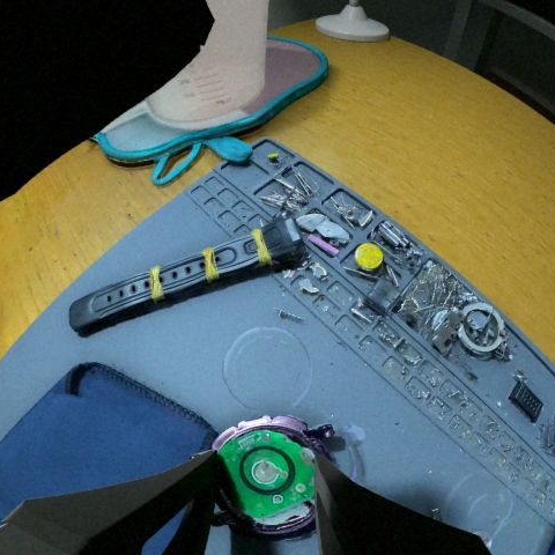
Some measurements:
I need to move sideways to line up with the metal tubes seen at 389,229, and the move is 6.2 centimetres to the right.
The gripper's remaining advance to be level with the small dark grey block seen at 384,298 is 4.3 centimetres.
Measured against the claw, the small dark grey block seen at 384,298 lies right.
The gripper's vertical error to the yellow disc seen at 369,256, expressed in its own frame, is 7.9 centimetres up.
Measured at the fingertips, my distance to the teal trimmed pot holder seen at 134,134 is 23.9 centimetres.
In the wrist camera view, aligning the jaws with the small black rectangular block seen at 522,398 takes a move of 12.8 centimetres to the right and 0.8 centimetres up.
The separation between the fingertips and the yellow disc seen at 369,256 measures 10.6 centimetres.
